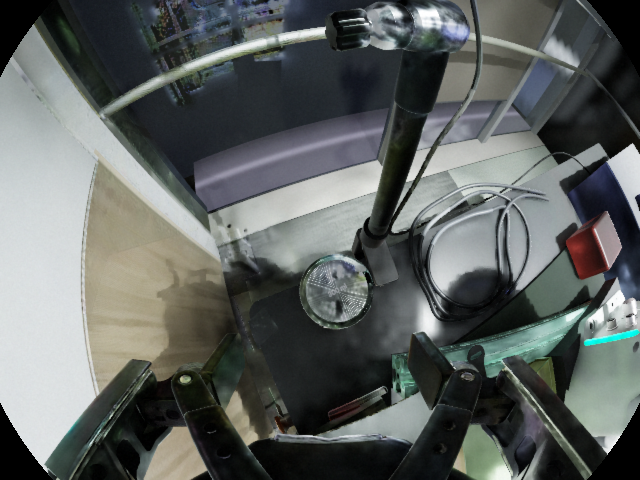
Give me the fingertip distance to the metal cylindrical container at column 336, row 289. (in mm)
=> 69 mm
What's the left-right and up-down distance between where the gripper is pointing and the red box at column 598, row 235 (mm)?
=> 397 mm right / 51 mm up
Alignment to point column 586, row 260, two components please: lateral and vertical. (in mm)
=> 402 mm right / 11 mm up
offset fingertips→point column 281, row 358, gripper frame, all three axes
(in mm)
=> 43 mm left / 84 mm down / 99 mm forward
Side offset from my fingertips to the cable coil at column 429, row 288 (mm)?
=> 116 mm right
Would you say point column 415, row 422 is left or right of the gripper?
=> Right
